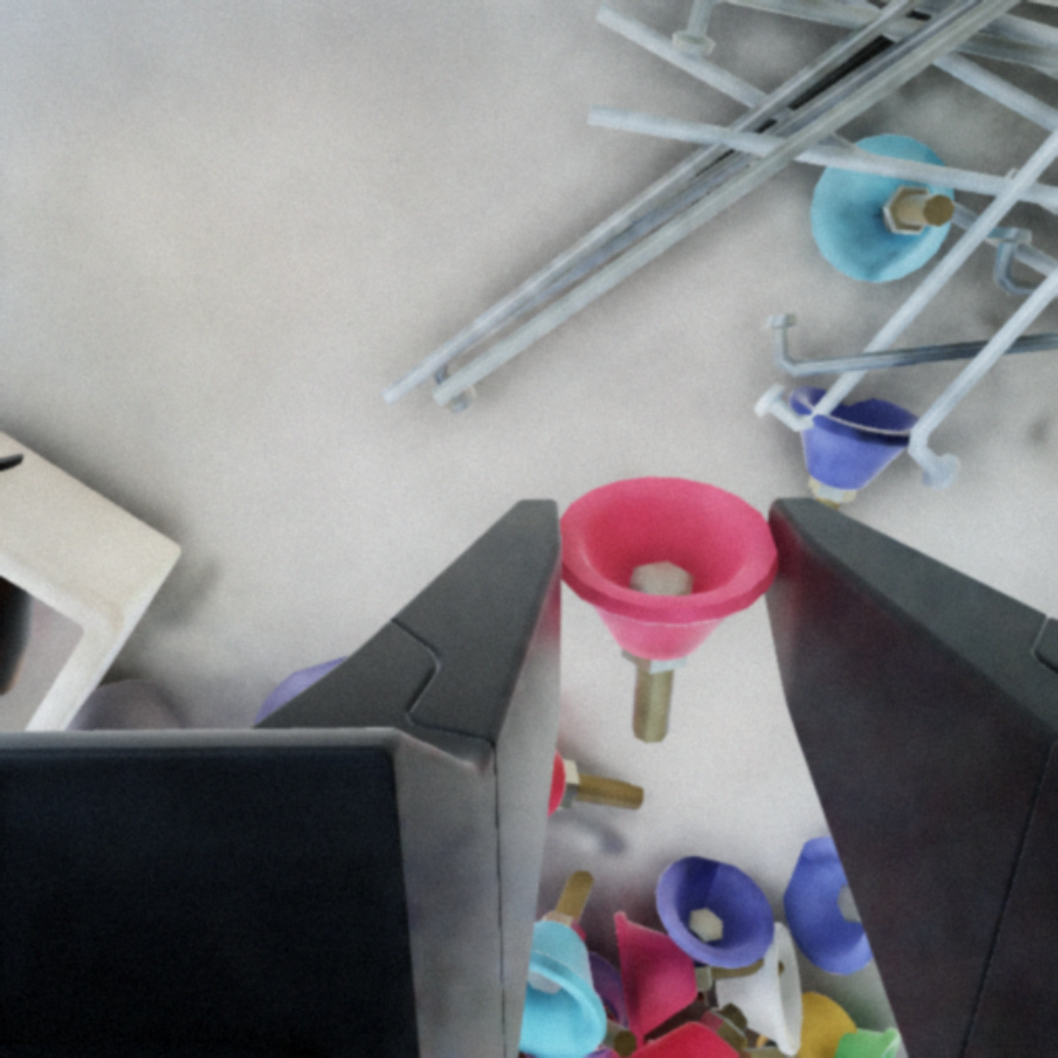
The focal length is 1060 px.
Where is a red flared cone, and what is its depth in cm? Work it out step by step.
Location: (632, 549)
Edge pixels: (605, 625), (775, 547)
Size in the image = sqrt((775 - 605)^2 + (625 - 547)^2) = 187 px
Physical size ≈ 1.9 cm
Distance from the camera = focal length * physical size / size in the image = 1060 * 1.9 / 187 = 10.8 cm
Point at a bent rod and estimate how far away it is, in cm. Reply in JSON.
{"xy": [949, 465], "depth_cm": 14.8}
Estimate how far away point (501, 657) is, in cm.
7.0
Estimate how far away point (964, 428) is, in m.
0.173
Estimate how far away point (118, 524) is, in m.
0.167
